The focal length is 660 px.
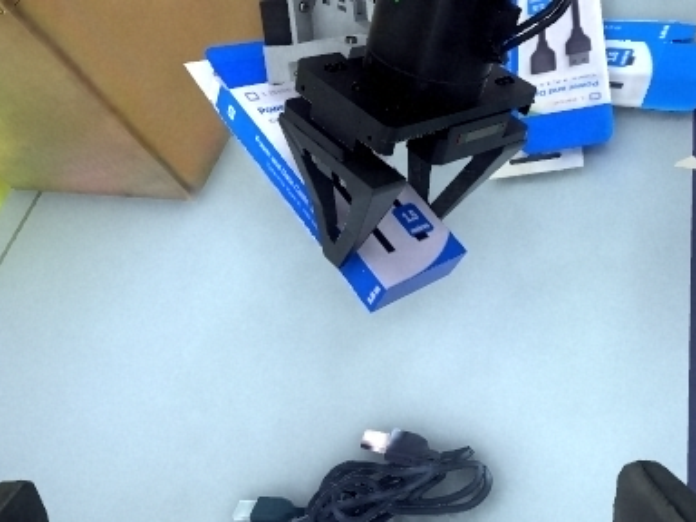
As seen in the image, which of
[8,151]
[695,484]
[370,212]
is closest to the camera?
[370,212]

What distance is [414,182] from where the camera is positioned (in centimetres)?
37.2

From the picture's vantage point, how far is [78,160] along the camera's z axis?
578 mm

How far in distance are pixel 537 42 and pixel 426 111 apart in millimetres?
271

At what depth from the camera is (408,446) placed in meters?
0.36

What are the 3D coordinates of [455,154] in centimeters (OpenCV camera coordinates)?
(4.9, -4.8, 29.6)

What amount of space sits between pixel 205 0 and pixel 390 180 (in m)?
0.37

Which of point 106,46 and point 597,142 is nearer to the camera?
point 597,142

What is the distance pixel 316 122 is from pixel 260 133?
0.261ft

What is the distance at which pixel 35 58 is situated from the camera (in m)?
0.46

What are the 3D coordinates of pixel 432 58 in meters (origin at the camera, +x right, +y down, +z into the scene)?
(0.034, -0.083, 0.268)

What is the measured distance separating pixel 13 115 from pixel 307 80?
1.199ft

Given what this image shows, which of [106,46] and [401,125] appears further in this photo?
[106,46]

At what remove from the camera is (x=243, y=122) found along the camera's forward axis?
370 mm

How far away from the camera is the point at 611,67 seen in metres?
0.47

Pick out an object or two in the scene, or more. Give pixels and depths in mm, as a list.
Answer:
- flat carton (633,44): 471 mm

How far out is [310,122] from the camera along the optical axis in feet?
0.95

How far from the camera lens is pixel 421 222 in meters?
0.36
